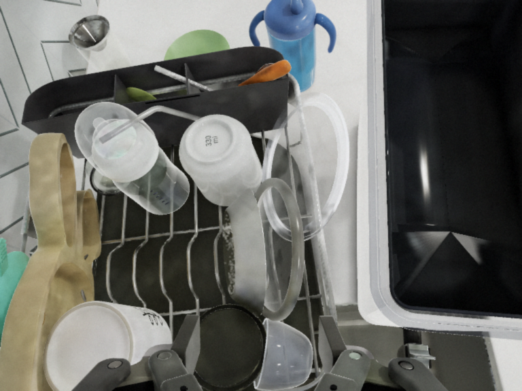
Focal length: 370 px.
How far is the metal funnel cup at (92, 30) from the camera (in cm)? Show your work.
Actual size ≈ 6.6 cm
Endpoints: (69, 42), (109, 23)
Apparent size = √((109 − 69)² + (42 − 23)²) = 44 px
Distance = focal length × actual size / apparent size = 370 × 6.6 / 44 = 55.5 cm
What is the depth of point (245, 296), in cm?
34.5
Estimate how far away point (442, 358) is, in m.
0.57
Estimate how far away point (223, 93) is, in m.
0.40
